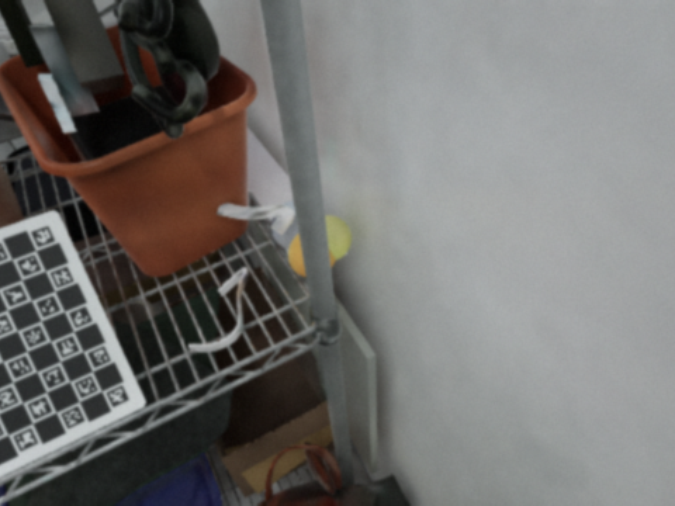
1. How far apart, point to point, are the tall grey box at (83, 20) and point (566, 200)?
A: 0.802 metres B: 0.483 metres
B
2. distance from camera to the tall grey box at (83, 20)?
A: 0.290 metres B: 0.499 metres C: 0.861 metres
B
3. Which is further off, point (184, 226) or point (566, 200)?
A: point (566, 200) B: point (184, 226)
B
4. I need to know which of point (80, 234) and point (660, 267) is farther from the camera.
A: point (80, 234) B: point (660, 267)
A
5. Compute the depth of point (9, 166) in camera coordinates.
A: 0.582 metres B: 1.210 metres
B
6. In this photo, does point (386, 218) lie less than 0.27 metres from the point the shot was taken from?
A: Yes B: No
B
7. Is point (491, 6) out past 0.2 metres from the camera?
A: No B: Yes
B
